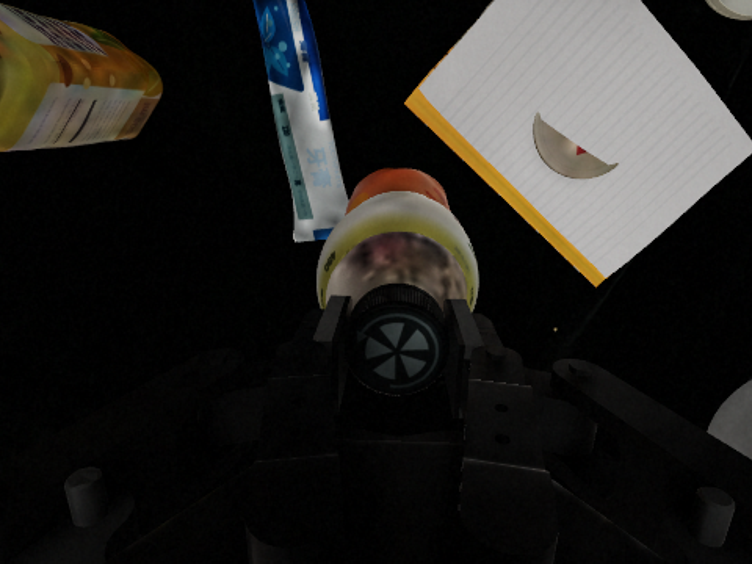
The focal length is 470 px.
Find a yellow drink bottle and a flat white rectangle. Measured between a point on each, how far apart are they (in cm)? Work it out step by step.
Yellow drink bottle: at (32, 86), depth ≈ 22.1 cm
Flat white rectangle: at (577, 88), depth ≈ 32.5 cm
Offset across the image ≈ 29.8 cm
Depth offset = 32.5 - 22.1 = 10.4 cm
Straight-line distance = √(offset across the image² + depth offset²) = √(29.8² + 10.4²) = 31.6 cm
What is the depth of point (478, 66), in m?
0.321
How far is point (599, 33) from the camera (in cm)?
31.2
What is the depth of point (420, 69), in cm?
33.5
